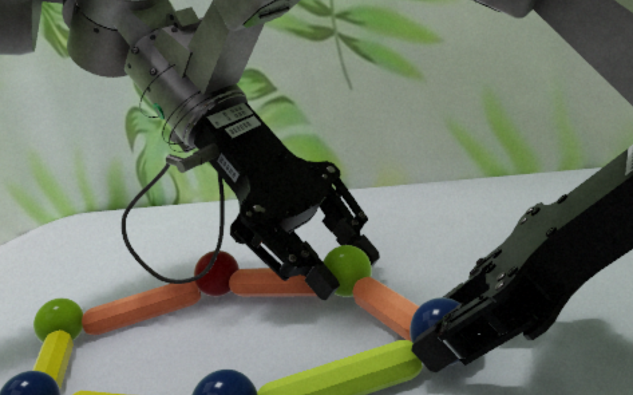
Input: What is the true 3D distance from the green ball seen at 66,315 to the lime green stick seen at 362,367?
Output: 25.9 centimeters
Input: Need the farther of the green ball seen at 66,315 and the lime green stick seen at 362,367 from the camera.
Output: the green ball
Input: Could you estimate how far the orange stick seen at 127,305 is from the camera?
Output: 54.9 centimeters
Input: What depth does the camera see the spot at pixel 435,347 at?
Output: 35.9 centimeters
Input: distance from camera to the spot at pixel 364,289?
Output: 46.0 centimeters
